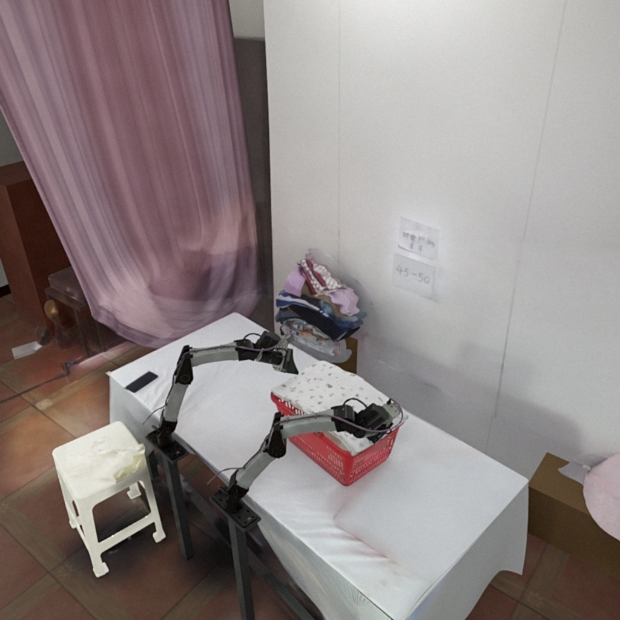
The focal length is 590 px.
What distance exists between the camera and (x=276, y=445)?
6.332ft

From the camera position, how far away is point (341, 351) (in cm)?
321.4

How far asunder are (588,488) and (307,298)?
64.50 inches

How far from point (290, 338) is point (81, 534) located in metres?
1.403

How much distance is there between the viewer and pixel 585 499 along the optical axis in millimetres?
2705

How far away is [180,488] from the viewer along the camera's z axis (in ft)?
8.438

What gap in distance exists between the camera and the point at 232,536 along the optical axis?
2.221 meters

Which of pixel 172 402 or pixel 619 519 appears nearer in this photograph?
pixel 172 402

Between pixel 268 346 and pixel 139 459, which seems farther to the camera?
pixel 139 459

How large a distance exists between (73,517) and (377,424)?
1.722 meters

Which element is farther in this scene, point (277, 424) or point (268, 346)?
point (268, 346)

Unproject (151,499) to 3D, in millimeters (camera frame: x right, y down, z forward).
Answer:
(-748, 893, 2753)

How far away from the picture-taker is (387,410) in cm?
197.3

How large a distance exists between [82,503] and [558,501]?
2.135 m

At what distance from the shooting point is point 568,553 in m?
2.795

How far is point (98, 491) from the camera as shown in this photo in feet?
8.300

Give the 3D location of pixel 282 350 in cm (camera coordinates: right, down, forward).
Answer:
(-11.1, 16.3, 236.2)
